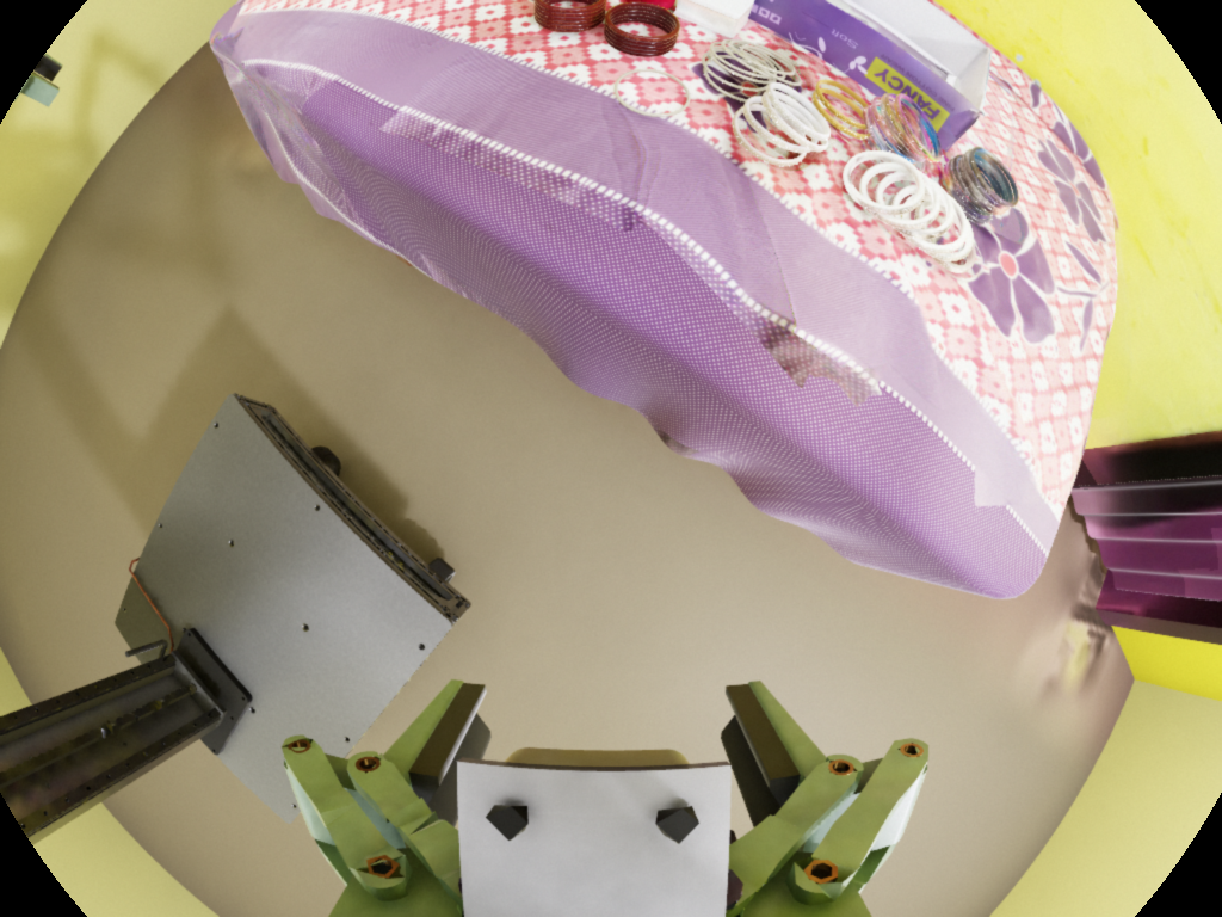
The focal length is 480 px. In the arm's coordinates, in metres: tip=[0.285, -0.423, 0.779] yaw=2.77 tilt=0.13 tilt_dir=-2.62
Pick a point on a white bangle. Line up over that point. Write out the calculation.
White bangle: at (909, 205)
Going straight down, the gripper lands at: (576, 528)
Gap right in the picture: about 0.243 m
Gap up in the picture: about 0.289 m
Picture right, in the arm's axes = (cos(yaw), sin(yaw)) = (cos(2.77), sin(2.77)) = (-0.932, 0.363)
Picture up, in the arm's axes = (-sin(yaw), cos(yaw)) = (-0.363, -0.932)
Move = gap right * picture right + gap up * picture up = 0.243 * (-0.932, 0.363) + 0.289 * (-0.363, -0.932) = (-0.331, -0.181) m
New position = tip + move = (0.285, -0.423) + (-0.331, -0.181) = (-0.046, -0.604) m
Length of the move = sqrt((-0.331)^2 + (-0.181)^2) = 0.377 m
Lined up before moving (within 0.02 m)? 0.377 >= 0.02, so no
